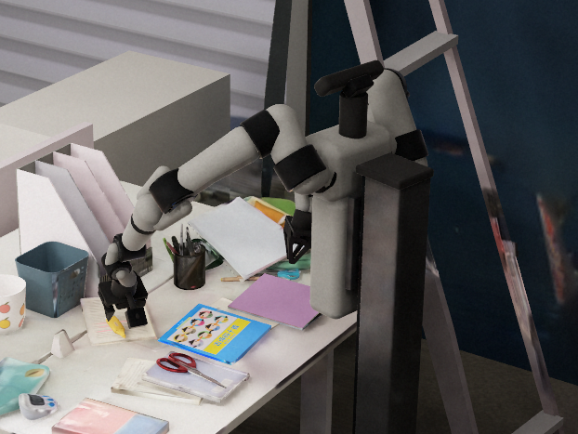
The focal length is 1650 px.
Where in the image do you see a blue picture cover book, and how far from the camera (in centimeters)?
(227, 329), 387.3 centimeters

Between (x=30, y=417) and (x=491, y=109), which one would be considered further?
(x=491, y=109)

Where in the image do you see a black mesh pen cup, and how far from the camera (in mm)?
(186, 279), 4075 mm

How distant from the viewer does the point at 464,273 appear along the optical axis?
5.164m

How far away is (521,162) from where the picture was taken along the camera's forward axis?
4.914 m

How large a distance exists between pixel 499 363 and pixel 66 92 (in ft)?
5.234

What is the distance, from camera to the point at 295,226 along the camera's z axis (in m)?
4.080

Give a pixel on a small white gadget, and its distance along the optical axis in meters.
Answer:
(32, 408), 3.503 meters

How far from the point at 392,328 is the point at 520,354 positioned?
5.600 feet

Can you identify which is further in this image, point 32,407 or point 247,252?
point 247,252

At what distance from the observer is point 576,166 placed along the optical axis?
189.80 inches

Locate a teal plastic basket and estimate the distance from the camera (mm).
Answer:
(61, 265), 4036 mm

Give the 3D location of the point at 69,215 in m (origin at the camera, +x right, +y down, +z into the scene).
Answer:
(-0.530, -0.004, 3.982)

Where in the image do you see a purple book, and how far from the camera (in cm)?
(287,302), 399.5 cm

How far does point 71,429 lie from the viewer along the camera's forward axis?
345.0 cm

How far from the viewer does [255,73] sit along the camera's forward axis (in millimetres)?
5949

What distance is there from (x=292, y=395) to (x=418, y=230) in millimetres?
1617

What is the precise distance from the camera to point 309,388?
4.418 meters

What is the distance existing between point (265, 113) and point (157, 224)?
33.0cm

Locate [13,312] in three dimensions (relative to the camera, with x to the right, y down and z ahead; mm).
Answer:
(-642, 223, 3846)

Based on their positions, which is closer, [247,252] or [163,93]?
[247,252]

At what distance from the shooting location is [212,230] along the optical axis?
424.6 centimetres
